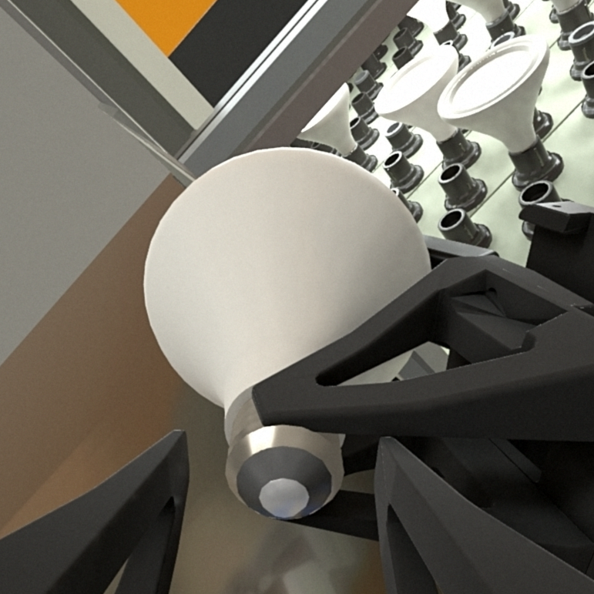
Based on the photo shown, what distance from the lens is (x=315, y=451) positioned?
0.11 meters

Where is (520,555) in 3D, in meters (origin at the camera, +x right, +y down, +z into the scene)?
(0.028, 0.032, 0.061)

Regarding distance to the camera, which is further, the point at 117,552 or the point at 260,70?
the point at 260,70

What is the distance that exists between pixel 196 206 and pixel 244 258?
3.5cm

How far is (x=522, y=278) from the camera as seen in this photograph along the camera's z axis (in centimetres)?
13.6

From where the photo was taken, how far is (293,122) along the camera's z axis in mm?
341

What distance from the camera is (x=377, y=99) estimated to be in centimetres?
73.9

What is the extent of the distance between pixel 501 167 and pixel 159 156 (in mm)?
720

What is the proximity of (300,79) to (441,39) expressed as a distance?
0.80 meters

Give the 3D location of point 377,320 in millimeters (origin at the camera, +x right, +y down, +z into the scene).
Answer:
(22, 7, 136)

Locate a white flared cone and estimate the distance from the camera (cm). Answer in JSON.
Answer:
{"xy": [491, 82], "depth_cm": 57.6}

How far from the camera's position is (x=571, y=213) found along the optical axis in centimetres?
13.8

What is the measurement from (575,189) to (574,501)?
565mm

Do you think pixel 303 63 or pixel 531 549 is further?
pixel 303 63

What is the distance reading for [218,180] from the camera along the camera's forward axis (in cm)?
18.2

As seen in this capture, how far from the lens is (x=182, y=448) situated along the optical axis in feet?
0.34

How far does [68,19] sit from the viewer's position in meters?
0.31

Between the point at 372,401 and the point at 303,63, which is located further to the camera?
the point at 303,63
